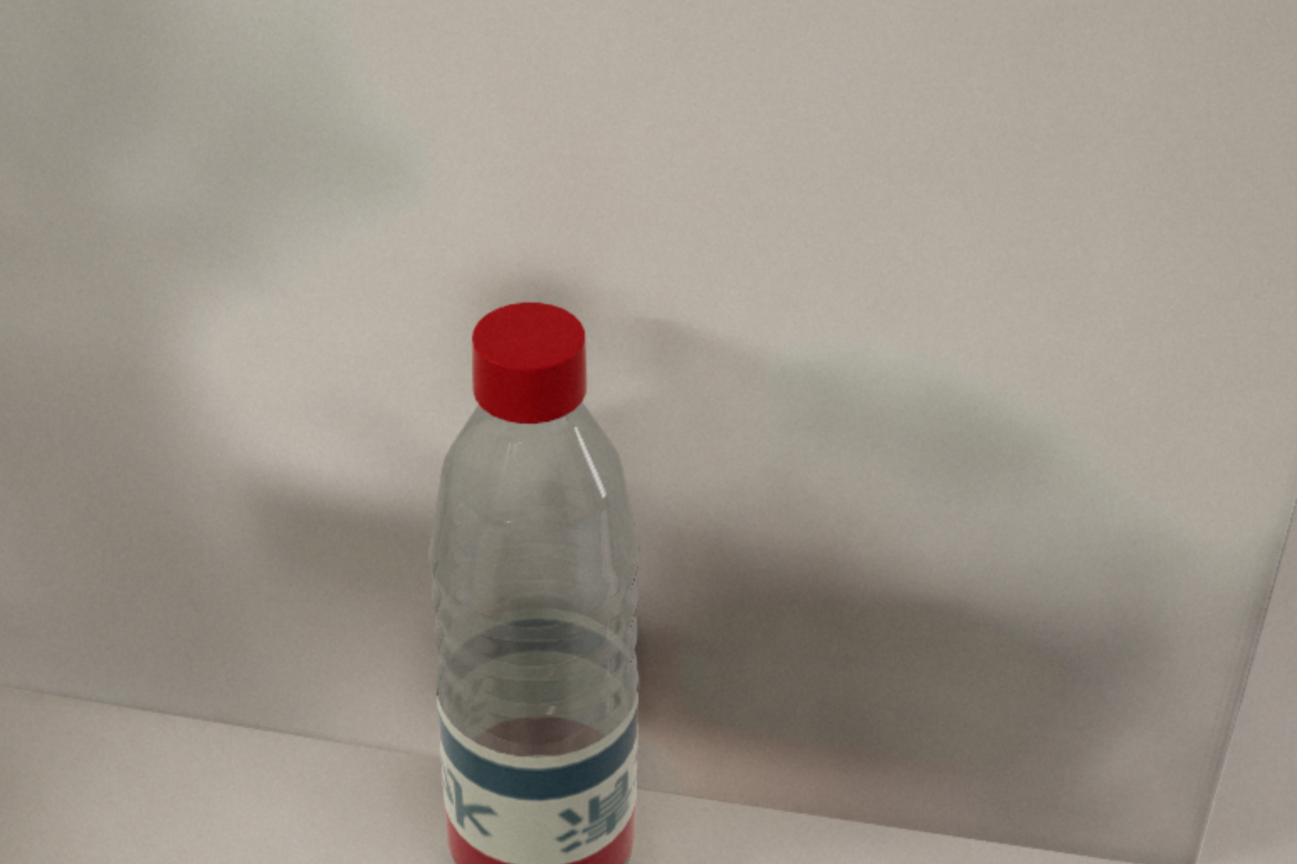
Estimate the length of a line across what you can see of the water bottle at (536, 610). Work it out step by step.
Actual size ≈ 6.0 cm
Opposite edges: (433, 610), (634, 610)
Apparent size = 634 - 433 = 201 px
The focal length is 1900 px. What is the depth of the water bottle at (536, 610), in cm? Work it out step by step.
Distance = focal length · actual size / apparent size = 1900 · 6.0 / 201 = 56.7 cm
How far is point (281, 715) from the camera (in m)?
0.692
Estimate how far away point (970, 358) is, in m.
0.533
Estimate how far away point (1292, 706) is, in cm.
70.4
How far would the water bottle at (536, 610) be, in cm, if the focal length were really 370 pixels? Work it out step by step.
Distance = focal length · actual size / apparent size = 370 · 6.0 / 201 = 11.0 cm
